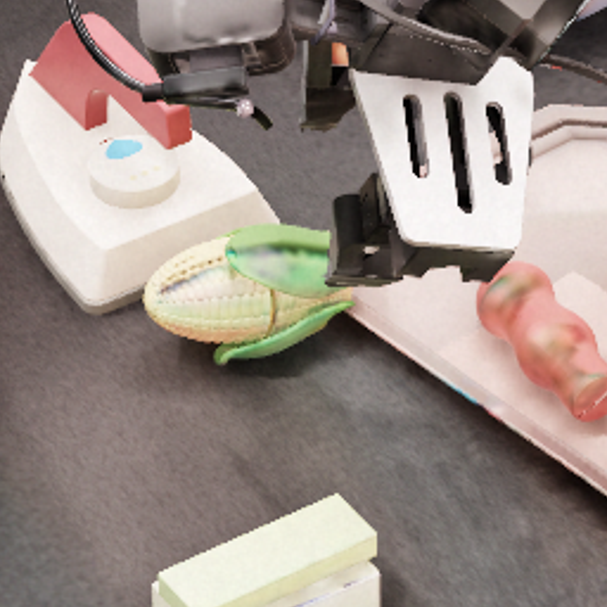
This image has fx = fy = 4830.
the red wavy toy @ (544, 340) depth (from camera): 5.6 feet.
range to the pale yellow block @ (247, 582): 5.3 feet.
pixel (473, 72) camera depth: 5.2 feet.
point-to-point distance pixel (420, 546)–the red wavy toy @ (544, 340): 0.3 feet.
pixel (240, 10) camera depth: 5.1 feet.
pixel (420, 546) range from camera: 5.5 feet.
lens-to-pixel (563, 164) distance: 6.0 feet.
